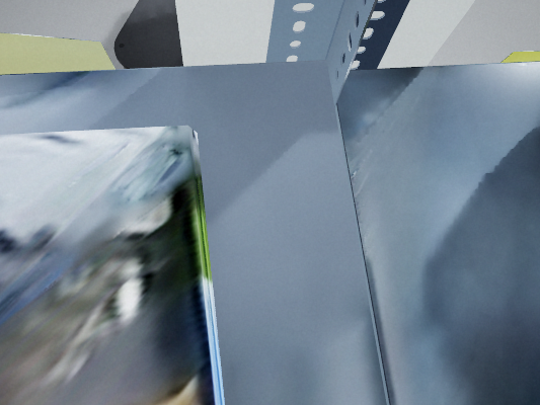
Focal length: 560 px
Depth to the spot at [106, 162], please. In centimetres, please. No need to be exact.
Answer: 32 centimeters
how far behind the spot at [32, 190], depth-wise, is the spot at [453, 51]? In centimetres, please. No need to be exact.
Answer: 172 centimeters
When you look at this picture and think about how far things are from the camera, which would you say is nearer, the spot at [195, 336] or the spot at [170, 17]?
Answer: the spot at [195, 336]
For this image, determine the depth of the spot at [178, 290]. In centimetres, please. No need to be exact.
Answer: 30 centimeters
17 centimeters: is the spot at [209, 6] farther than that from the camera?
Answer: yes
